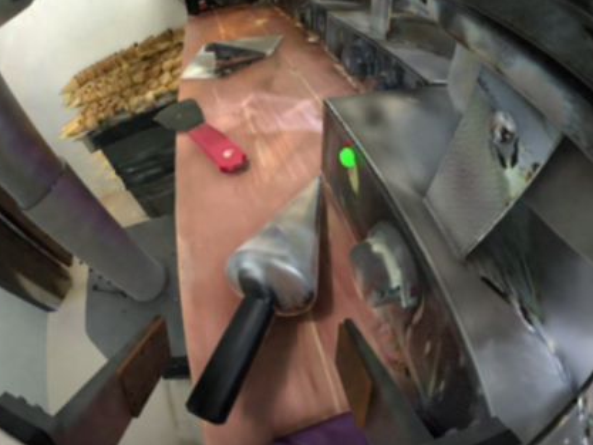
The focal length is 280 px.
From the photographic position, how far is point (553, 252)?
11.6 cm

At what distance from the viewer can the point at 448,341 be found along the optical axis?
109 mm

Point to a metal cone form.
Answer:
(275, 266)

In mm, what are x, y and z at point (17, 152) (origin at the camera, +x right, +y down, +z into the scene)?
(-493, -127, 296)

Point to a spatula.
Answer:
(177, 115)

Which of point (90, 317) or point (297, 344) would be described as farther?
point (90, 317)

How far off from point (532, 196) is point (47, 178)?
0.656 m

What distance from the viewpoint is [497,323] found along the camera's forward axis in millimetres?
100

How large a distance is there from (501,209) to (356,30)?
316mm

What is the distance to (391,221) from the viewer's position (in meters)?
0.145

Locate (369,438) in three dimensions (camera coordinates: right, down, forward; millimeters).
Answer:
(28, 77, 75)

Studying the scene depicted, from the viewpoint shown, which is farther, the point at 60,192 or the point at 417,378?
the point at 60,192

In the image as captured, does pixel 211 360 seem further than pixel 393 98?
No

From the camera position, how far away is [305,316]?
20.5 cm

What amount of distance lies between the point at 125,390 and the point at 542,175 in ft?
0.559

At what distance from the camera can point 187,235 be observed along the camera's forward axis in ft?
0.809

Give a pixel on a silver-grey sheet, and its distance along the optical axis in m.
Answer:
(243,56), 0.412 m

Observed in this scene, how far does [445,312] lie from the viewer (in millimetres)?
109

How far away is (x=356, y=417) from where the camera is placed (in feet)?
0.279

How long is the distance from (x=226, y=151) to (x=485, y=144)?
0.256 metres
